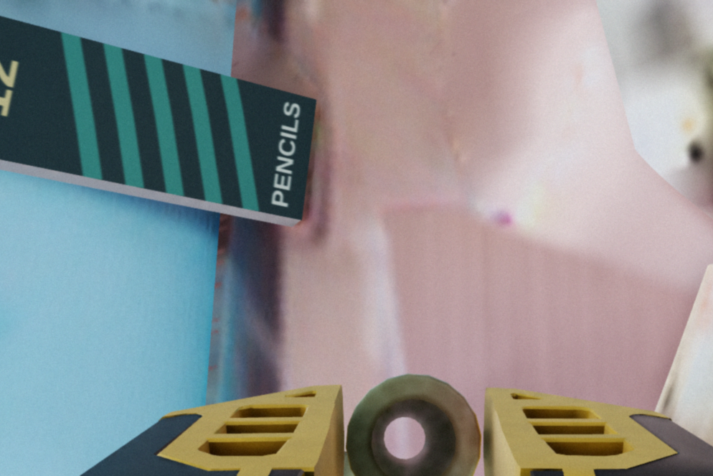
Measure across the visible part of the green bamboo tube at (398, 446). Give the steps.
Physical size ≈ 2.2 cm
Edges: (347, 459), (479, 426)
Size in the image = √((479 − 347)² + (459 − 426)²) = 136 px
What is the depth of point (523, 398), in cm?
15.9
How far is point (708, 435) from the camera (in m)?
0.269
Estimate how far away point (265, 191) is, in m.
0.431
